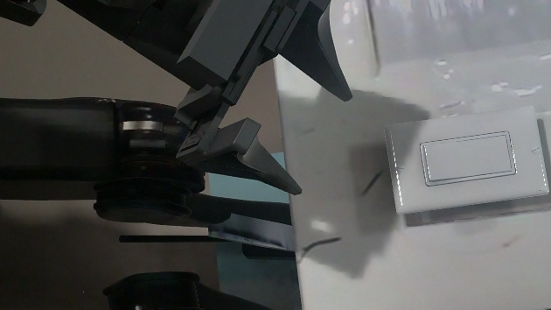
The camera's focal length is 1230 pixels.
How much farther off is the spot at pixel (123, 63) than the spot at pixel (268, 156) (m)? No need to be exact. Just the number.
1.0
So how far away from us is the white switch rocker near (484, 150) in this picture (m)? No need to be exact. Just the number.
0.9
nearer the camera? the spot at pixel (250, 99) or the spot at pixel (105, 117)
spot at pixel (105, 117)
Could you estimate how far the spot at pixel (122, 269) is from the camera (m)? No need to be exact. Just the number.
1.7
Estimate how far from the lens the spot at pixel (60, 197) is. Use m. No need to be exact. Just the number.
1.3
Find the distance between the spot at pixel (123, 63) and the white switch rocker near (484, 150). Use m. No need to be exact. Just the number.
1.0
